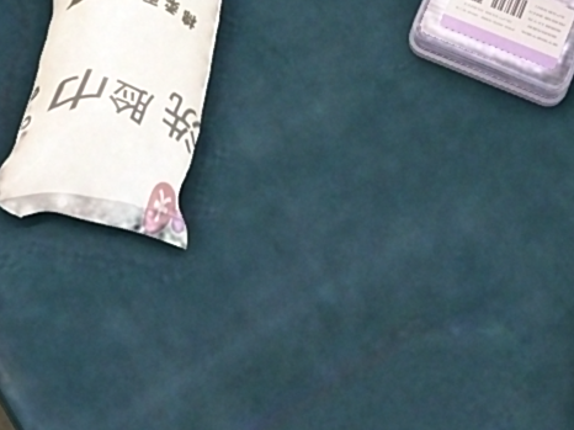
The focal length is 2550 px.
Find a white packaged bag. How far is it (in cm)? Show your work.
Pixel: (160, 5)
Endpoints: (40, 56), (206, 86)
Size in pixels = √((206 - 40)² + (86 - 56)²) = 169 px
True size ≈ 9.3 cm
Depth = focal length × true size / size in pixels = 2550 × 9.3 / 169 = 140.3 cm
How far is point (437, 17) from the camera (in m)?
1.433
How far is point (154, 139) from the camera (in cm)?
138.9
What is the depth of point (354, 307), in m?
1.391
